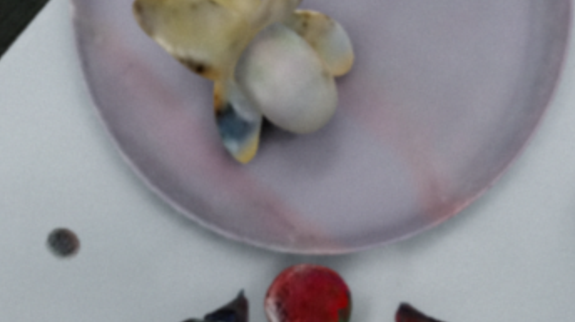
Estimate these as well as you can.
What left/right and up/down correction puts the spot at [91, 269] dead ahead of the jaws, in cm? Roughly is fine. 14 cm to the left, then 2 cm up
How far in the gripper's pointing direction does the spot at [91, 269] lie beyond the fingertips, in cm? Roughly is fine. 1 cm
